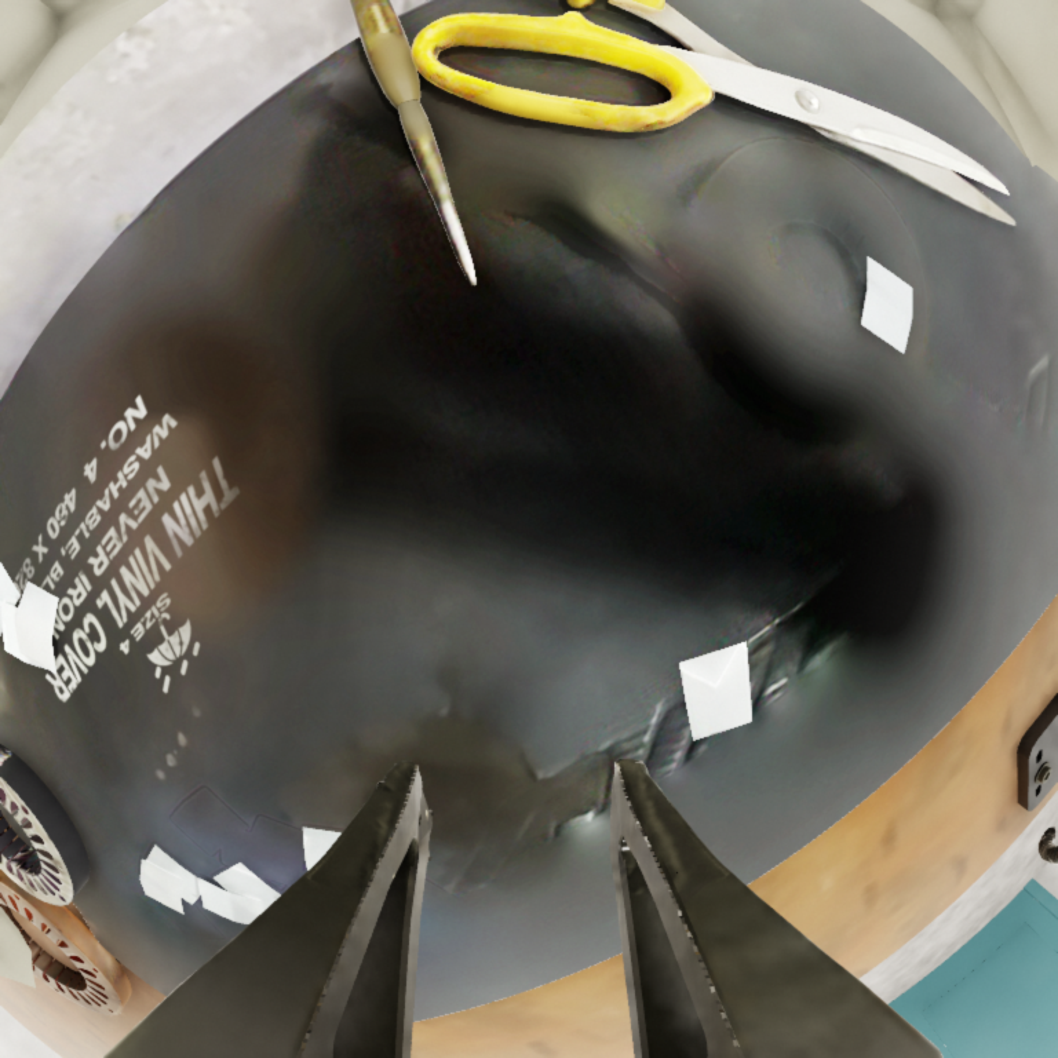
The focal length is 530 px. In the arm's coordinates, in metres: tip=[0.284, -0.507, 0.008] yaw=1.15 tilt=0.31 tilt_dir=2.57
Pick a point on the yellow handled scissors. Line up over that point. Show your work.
Yellow handled scissors: at (682, 68)
Spot straight below the gripper: (507, 671)
Offset right in the picture ~ 0.055 m
Offset up in the picture ~ 0.186 m
Picture right, in the arm's axes = (cos(yaw), sin(yaw)) = (cos(1.15), sin(1.15)) = (0.408, 0.913)
Picture up, in the arm's axes = (-sin(yaw), cos(yaw)) = (-0.913, 0.408)
Move = offset right * picture right + offset up * picture up = 0.055 * (0.408, 0.913) + 0.186 * (-0.913, 0.408) = (-0.147, 0.126) m
New position = tip + move = (0.284, -0.507) + (-0.147, 0.126) = (0.137, -0.381) m
Distance to move = sqrt((-0.147)**2 + 0.126**2) = 0.194 m
Lined up to begin with (within 0.02 m)? 0.194 >= 0.02, so no
